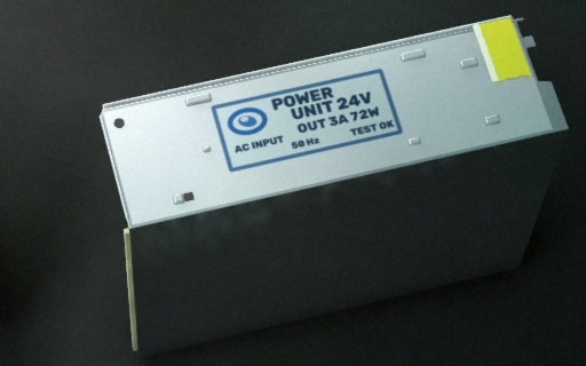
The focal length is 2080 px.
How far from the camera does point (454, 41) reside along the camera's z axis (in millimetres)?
590

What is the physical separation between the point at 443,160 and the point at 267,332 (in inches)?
4.25

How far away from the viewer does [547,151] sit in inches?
23.23

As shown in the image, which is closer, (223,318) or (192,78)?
(223,318)

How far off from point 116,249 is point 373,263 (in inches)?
3.50

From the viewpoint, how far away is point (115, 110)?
57.6 cm

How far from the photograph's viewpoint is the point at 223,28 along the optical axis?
27.75 inches

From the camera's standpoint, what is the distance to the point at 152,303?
61.2cm

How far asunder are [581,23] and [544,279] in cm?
9.8

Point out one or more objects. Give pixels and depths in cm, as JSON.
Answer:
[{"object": "power supply", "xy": [232, 223], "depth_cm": 57.6}]

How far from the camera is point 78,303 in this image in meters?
0.658

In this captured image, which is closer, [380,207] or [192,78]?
[380,207]

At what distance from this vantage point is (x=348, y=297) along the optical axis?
0.651 m

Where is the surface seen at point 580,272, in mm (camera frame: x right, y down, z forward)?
(93, 29, 669)

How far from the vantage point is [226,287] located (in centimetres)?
61.6

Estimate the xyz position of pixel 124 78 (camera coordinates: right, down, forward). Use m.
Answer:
(-0.056, -0.035, 0.695)

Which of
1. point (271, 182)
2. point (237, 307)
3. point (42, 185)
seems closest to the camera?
point (271, 182)

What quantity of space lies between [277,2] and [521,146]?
0.154 meters
